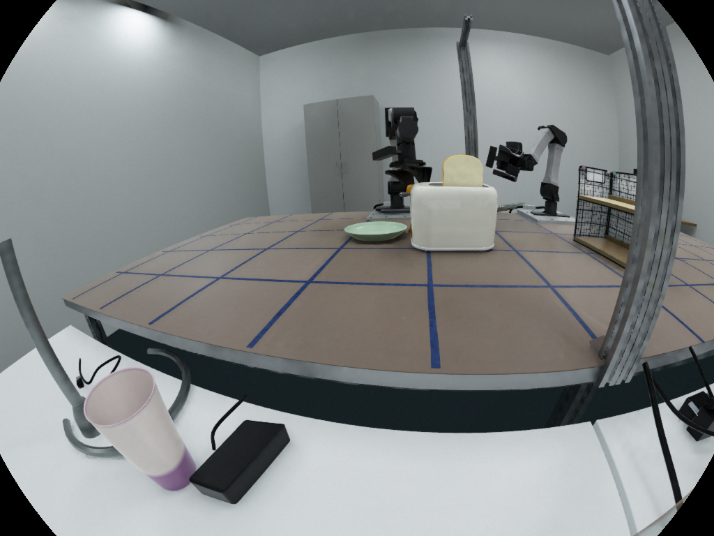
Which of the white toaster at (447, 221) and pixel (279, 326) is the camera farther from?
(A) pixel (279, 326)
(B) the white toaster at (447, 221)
B
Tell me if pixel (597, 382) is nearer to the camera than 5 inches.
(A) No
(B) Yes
A
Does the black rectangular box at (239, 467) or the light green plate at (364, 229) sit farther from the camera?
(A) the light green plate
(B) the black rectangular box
A
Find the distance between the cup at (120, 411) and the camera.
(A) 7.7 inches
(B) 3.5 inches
A
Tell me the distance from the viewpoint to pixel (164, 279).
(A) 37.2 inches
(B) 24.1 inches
B
